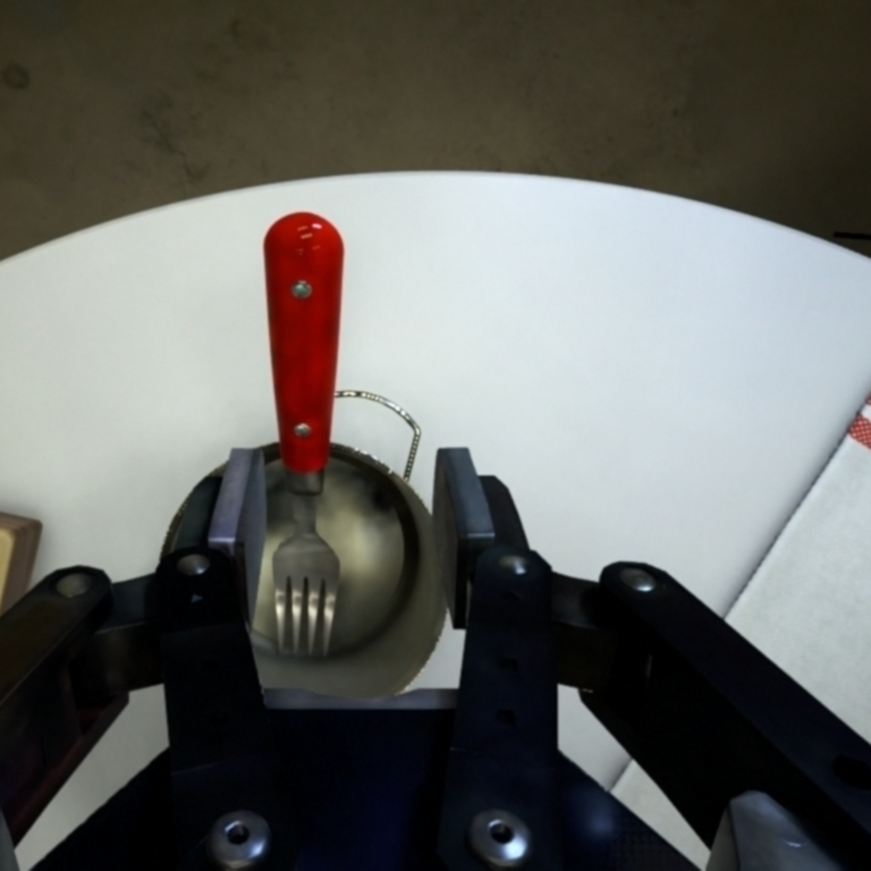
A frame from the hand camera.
Query: What's the lateral misalignment of the red-handled utensil seen at [305, 262] relative to the jaws? Roughly is fine. Use a full sentence.
Result: Measured sideways from the fingers, the position of the red-handled utensil seen at [305, 262] is 1cm left.
Query: How far in the gripper's pointing direction does the red-handled utensil seen at [305, 262] lie beyond the fingertips? Roughly is fine. Use a full sentence.
Result: Depth-wise, along the approach, the red-handled utensil seen at [305, 262] lies in front of the fingers by 4cm.
Query: If the end effector should aim straight at pixel [635, 254], what in-plane move is needed? Roughly is fine. Use a full sentence.
Result: You point straight at pixel [635, 254] after moving 12cm right and 1cm up.
Query: Fingertip proximity: pixel [455, 382] or pixel [18, 487]? Use a full sentence.
Result: Out of pixel [455, 382] and pixel [18, 487], the TCP is closer to pixel [455, 382].
Query: gripper pushed 40cm where it points... still short of pixel [635, 254]? Yes or no?
Result: no
Query: up or down, end-effector frame, gripper line to the red-handled utensil seen at [305, 262], how far
Roughly is fine. Use a full sentence.
Result: The up/down move of the end effector in its own frame that lines it up with the red-handled utensil seen at [305, 262] is 4cm up.
